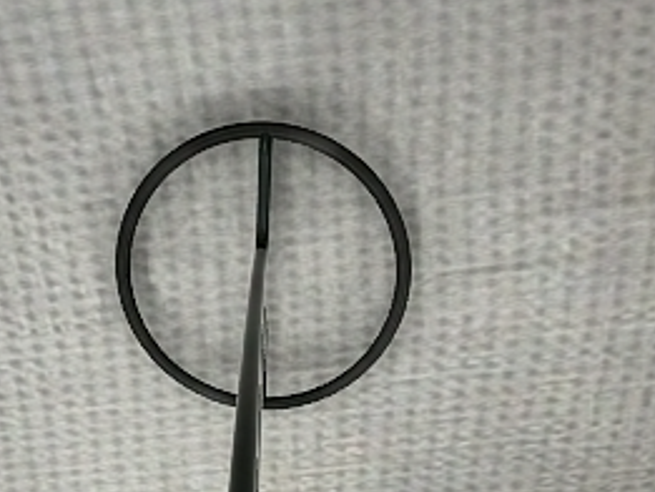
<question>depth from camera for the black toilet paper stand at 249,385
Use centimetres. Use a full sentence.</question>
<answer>From the lens, the black toilet paper stand at 249,385 is about 19.1 cm away.</answer>
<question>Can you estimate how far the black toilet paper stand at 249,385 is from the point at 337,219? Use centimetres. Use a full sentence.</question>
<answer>The black toilet paper stand at 249,385 lies at a distance from the point at 337,219 of about 17.5 cm.</answer>
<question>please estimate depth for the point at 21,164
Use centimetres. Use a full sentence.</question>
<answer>The point at 21,164 is at a depth of 34.6 cm.</answer>
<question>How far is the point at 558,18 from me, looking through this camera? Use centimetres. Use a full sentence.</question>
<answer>From the lens, the point at 558,18 is about 34.3 cm away.</answer>
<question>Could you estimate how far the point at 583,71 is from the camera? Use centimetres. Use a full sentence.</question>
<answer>The image puts the point at 583,71 at a depth of 34.8 cm.</answer>
